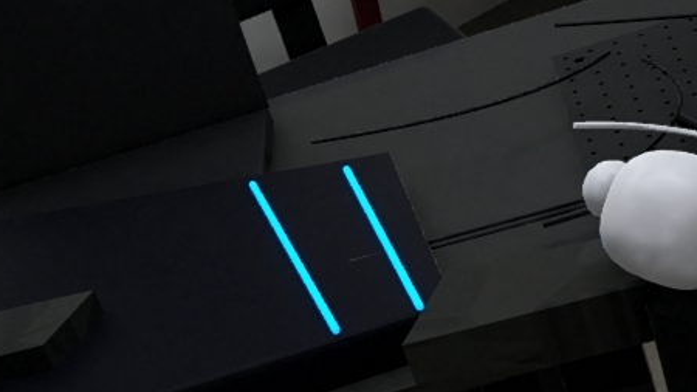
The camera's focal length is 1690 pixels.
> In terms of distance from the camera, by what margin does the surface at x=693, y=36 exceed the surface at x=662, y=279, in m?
0.5m
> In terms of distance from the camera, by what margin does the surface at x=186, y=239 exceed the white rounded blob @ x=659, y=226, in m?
0.4m
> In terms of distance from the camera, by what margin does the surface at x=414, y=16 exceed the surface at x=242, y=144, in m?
1.2m
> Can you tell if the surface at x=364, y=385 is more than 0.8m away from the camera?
yep
